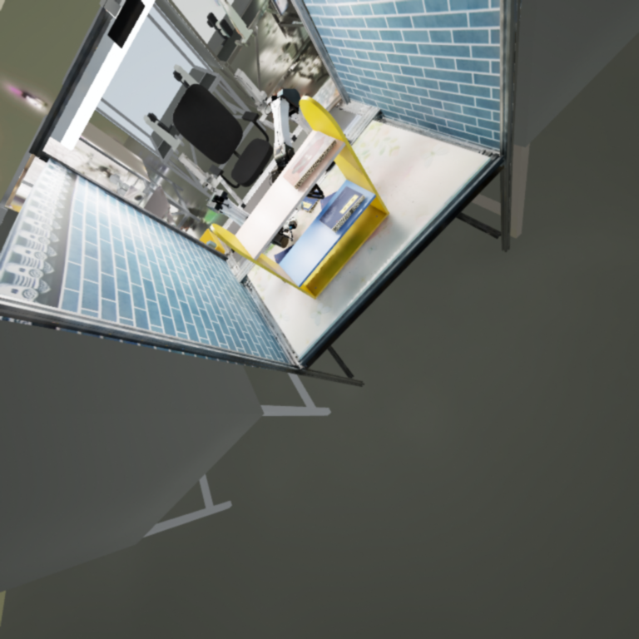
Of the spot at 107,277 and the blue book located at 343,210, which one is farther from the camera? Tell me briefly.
Probably the blue book located at 343,210.
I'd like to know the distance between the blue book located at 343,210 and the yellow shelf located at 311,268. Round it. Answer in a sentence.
The distance is about 11 in.
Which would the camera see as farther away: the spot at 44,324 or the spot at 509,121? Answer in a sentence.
That would be the spot at 509,121.
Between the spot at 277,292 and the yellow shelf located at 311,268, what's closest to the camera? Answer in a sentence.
The nearer one is the yellow shelf located at 311,268.
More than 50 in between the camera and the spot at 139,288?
No.
